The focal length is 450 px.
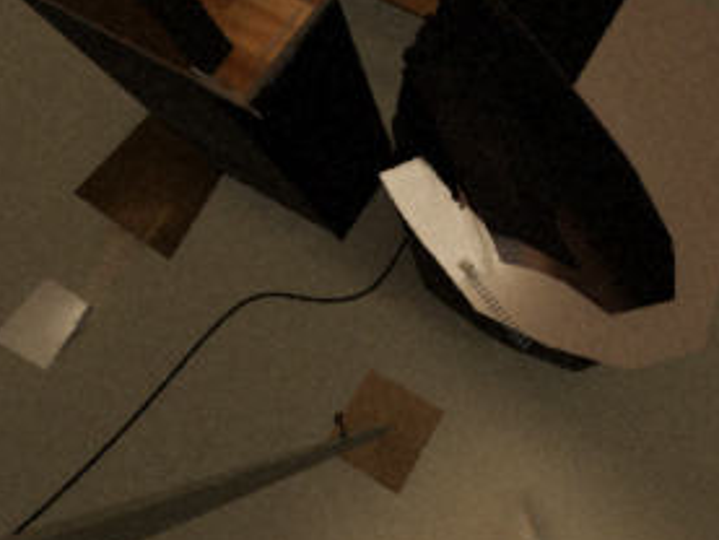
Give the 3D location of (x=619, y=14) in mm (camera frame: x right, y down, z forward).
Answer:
(335, -336, 534)

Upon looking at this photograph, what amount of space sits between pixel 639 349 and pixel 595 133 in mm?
250

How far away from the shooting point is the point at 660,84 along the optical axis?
19.46 inches

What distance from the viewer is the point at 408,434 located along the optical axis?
90.6 cm

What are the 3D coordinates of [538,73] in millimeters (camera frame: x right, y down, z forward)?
(212, -235, 509)

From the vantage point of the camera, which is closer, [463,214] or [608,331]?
[608,331]

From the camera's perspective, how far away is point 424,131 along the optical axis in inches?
20.67

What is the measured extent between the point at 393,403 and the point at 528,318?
1.749 ft

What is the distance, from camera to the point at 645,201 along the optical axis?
0.446 metres

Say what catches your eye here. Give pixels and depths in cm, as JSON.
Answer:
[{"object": "black cloth", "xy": [476, 123], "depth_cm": 49.4}, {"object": "bin", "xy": [595, 27], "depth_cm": 54.1}]

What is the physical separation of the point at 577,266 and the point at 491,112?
0.197 m

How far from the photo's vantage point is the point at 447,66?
517 mm

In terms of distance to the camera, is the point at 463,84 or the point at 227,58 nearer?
the point at 463,84

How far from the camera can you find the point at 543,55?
523 mm

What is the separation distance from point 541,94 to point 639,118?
0.128 m

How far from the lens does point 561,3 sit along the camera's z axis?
0.561 metres

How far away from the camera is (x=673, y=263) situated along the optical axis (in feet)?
1.406

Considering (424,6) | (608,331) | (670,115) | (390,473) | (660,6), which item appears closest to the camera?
(608,331)
